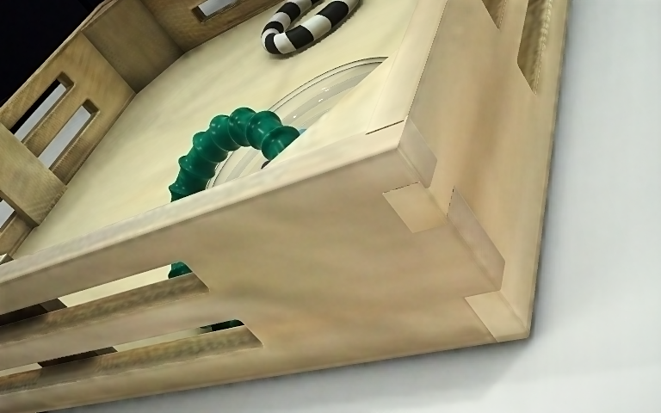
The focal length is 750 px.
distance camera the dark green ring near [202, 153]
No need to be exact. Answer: 21 cm
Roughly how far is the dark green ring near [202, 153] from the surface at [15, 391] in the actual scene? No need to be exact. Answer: 10 cm
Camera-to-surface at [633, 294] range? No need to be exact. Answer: 14 cm
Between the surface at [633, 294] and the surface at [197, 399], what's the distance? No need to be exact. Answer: 12 cm
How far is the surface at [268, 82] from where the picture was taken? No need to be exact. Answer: 35 cm
